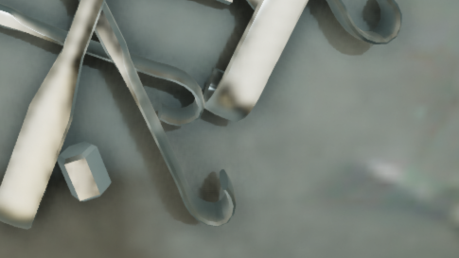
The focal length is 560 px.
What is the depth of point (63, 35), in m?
0.134
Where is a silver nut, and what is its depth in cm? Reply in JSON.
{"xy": [79, 174], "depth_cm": 14.2}
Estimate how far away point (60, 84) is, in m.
0.127
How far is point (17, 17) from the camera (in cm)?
13.2
